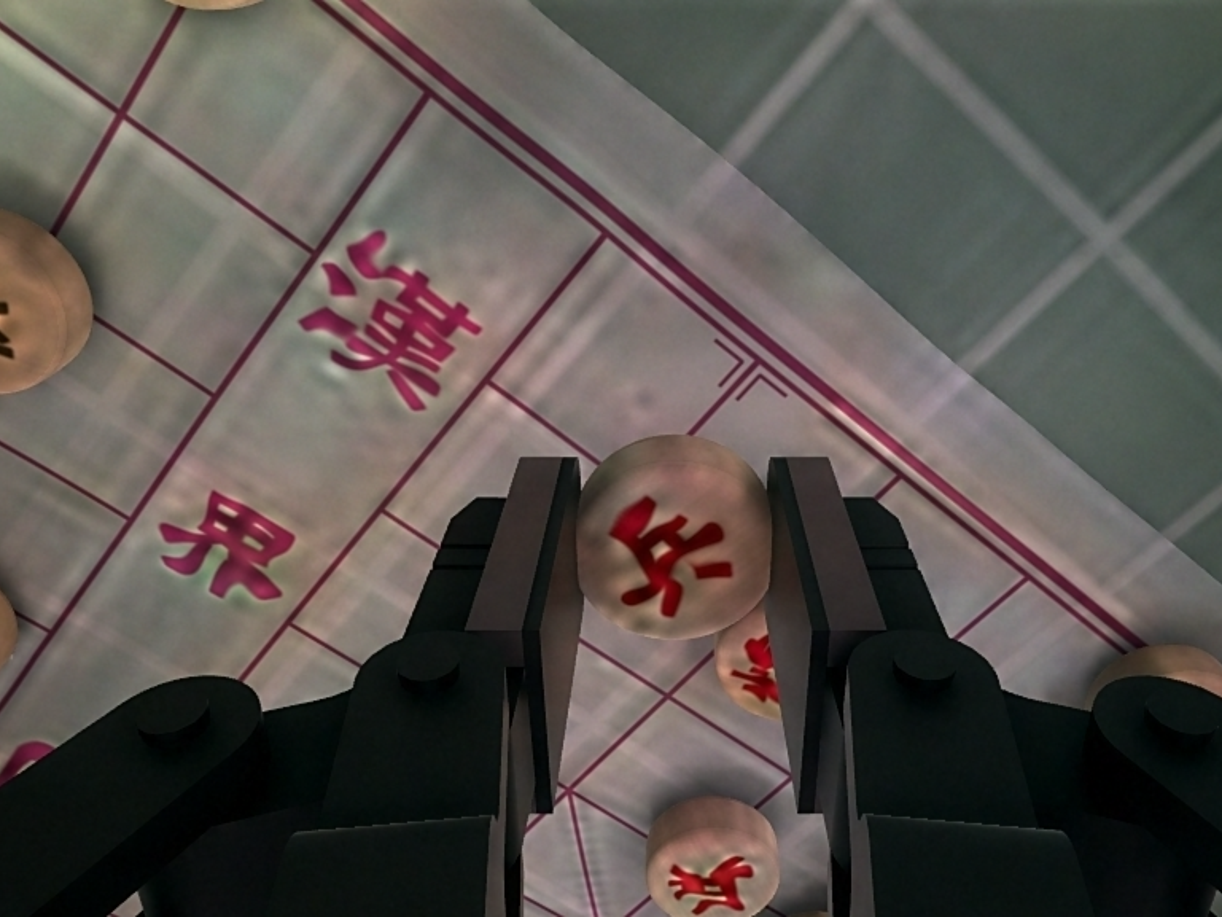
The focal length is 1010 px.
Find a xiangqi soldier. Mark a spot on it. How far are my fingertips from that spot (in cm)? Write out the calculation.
Where the fingertips would meet: pixel (674, 552), depth ~ 12.0 cm
Xiangqi soldier: pixel (656, 577), depth ~ 12.1 cm
Ahead = object depth - fingertip depth = 12.1 - 12.0 = 0.1 cm
Right of the fingertips ~ -0.2 cm
Down from the fingertips ~ 0.3 cm
Total distance = sqrt(ahead**2 + right**2 + down**2) = sqrt(0.1**2 + (-0.2)**2 + 0.3**2) = 0.4 cm
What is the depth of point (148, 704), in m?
0.076
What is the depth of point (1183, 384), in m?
0.155
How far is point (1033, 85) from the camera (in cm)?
13.6
